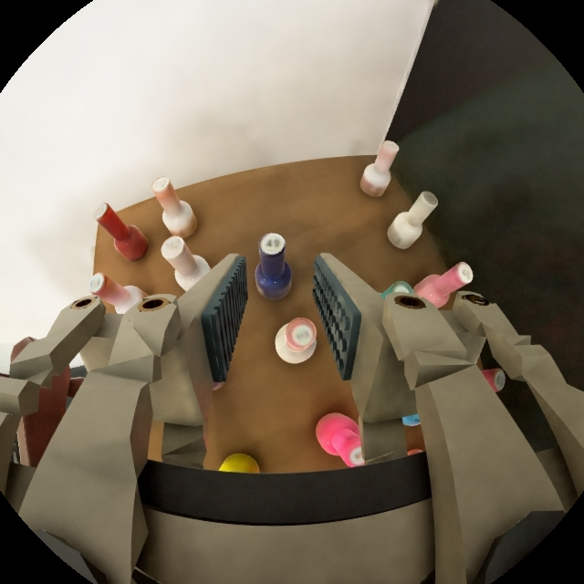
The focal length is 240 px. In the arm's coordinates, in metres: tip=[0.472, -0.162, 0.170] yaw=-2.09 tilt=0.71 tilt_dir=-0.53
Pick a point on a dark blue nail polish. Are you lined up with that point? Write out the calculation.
Dark blue nail polish: pixel (284, 286)
Going straight down, the gripper lands at: (279, 325)
Offset right in the image: about 0.004 m
Offset up in the image: about 0.025 m
Image right, in the arm's axes = (cos(yaw), sin(yaw)) = (cos(-2.09), sin(-2.09)) = (-0.496, -0.868)
Image up, in the arm's axes = (-sin(yaw), cos(yaw)) = (0.868, -0.496)
Move = offset right * image right + offset up * image up = 0.004 * (-0.496, -0.868) + 0.025 * (0.868, -0.496) = (0.020, -0.016) m
New position = tip + move = (0.472, -0.162) + (0.020, -0.016) = (0.492, -0.178) m
Distance to move = sqrt(0.020^2 + (-0.016)^2) = 0.026 m
Lined up (within 0.02 m)? 0.026 >= 0.02, so no
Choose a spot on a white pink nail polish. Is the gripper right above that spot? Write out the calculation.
White pink nail polish: pixel (376, 180)
Going straight down, the gripper lands at: (279, 325)
Offset right in the image: about 0.103 m
Offset up in the image: about 0.144 m
Image right, in the arm's axes = (cos(yaw), sin(yaw)) = (cos(-2.09), sin(-2.09)) = (-0.496, -0.868)
Image up, in the arm's axes = (-sin(yaw), cos(yaw)) = (0.868, -0.496)
Move = offset right * image right + offset up * image up = 0.103 * (-0.496, -0.868) + 0.144 * (0.868, -0.496) = (0.074, -0.161) m
New position = tip + move = (0.472, -0.162) + (0.074, -0.161) = (0.546, -0.323) m
Distance to move = sqrt(0.074^2 + (-0.161)^2) = 0.177 m
Lined up (within 0.02 m)? 0.177 >= 0.02, so no
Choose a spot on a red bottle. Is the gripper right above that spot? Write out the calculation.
Red bottle: pixel (136, 246)
Going straight down, the gripper lands at: (279, 325)
Offset right in the image: about -0.137 m
Offset up in the image: about 0.070 m
Image right, in the arm's axes = (cos(yaw), sin(yaw)) = (cos(-2.09), sin(-2.09)) = (-0.496, -0.868)
Image up, in the arm's axes = (-sin(yaw), cos(yaw)) = (0.868, -0.496)
Move = offset right * image right + offset up * image up = -0.137 * (-0.496, -0.868) + 0.070 * (0.868, -0.496) = (0.129, 0.084) m
New position = tip + move = (0.472, -0.162) + (0.129, 0.084) = (0.601, -0.078) m
Distance to move = sqrt(0.129^2 + 0.084^2) = 0.154 m
Lined up (within 0.02 m)? 0.154 >= 0.02, so no
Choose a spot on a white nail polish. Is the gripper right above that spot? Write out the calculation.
White nail polish: pixel (411, 228)
Going straight down, the gripper lands at: (279, 325)
Offset right in the image: about 0.125 m
Offset up in the image: about 0.080 m
Image right, in the arm's axes = (cos(yaw), sin(yaw)) = (cos(-2.09), sin(-2.09)) = (-0.496, -0.868)
Image up, in the arm's axes = (-sin(yaw), cos(yaw)) = (0.868, -0.496)
Move = offset right * image right + offset up * image up = 0.125 * (-0.496, -0.868) + 0.080 * (0.868, -0.496) = (0.007, -0.148) m
New position = tip + move = (0.472, -0.162) + (0.007, -0.148) = (0.479, -0.310) m
Distance to move = sqrt(0.007^2 + (-0.148)^2) = 0.148 m
Lined up (within 0.02 m)? 0.148 >= 0.02, so no
